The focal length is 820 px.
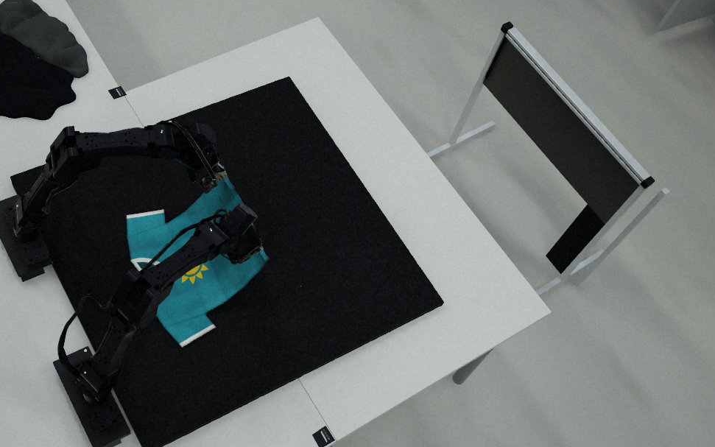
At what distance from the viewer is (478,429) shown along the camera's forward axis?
3136 millimetres

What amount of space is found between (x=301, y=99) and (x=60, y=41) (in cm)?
83.4

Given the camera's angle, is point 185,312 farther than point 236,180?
No

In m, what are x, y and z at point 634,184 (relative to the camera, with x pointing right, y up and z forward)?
(0.989, 0.139, 2.914)

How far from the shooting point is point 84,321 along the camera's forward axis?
7.568 feet

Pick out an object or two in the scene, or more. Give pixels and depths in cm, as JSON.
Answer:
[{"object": "dark towels", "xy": [15, 75], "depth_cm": 267.6}]

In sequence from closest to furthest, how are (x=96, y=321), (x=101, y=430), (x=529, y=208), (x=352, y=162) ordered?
(x=101, y=430), (x=96, y=321), (x=352, y=162), (x=529, y=208)

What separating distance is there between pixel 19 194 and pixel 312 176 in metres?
0.90

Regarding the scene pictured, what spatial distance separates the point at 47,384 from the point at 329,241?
0.92 m

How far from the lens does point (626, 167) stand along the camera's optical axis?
2890 mm

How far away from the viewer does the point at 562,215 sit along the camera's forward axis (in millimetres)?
3715

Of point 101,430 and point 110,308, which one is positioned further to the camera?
point 110,308

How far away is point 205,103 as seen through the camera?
278.3cm

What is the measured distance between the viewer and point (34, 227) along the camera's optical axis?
2254 millimetres

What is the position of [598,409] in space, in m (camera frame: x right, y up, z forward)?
(0.964, -0.743, 3.269)

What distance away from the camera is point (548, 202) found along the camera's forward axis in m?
3.74

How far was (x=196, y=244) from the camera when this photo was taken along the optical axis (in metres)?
1.97

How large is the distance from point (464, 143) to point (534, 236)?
21.63 inches
